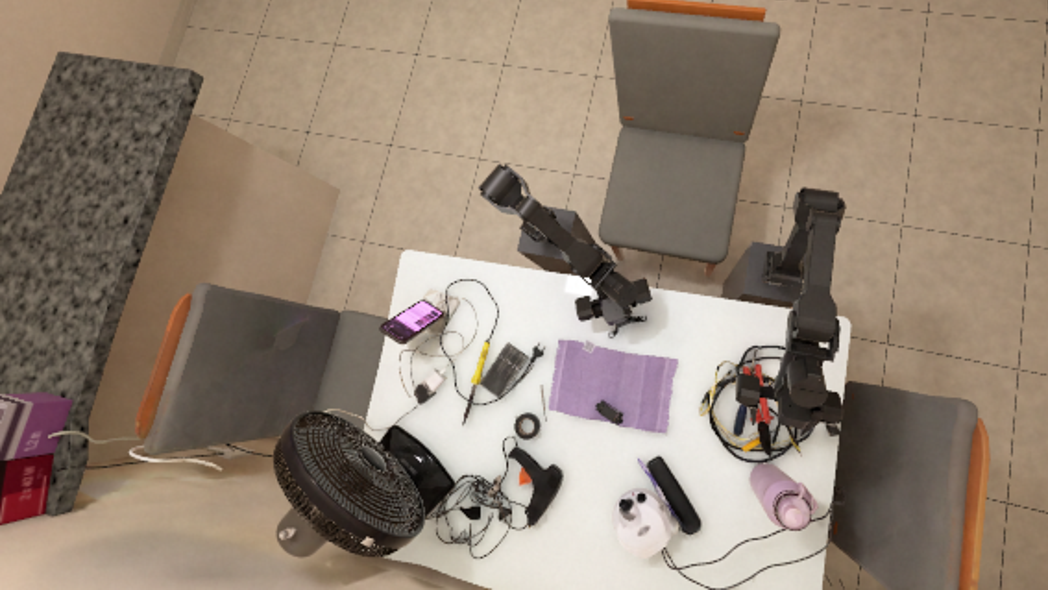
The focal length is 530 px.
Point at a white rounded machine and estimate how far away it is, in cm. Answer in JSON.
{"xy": [653, 524], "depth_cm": 121.3}
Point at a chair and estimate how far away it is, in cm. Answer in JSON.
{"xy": [668, 141], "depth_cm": 178.1}
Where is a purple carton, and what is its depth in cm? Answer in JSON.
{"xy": [48, 409], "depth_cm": 125.8}
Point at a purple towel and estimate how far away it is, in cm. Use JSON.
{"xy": [649, 391], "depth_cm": 135.1}
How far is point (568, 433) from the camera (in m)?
1.36
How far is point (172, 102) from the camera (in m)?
1.43
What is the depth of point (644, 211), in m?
1.75
